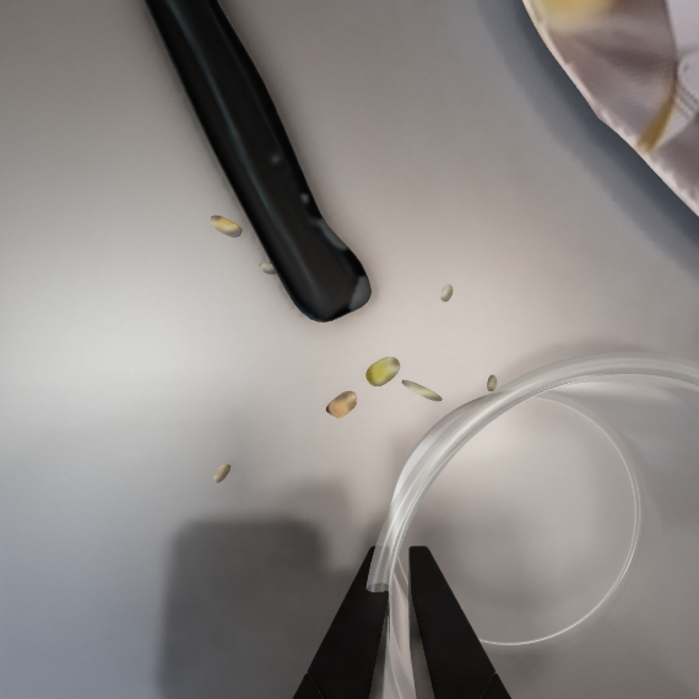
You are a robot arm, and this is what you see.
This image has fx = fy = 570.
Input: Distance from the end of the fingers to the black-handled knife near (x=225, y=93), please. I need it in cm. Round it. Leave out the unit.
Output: 13
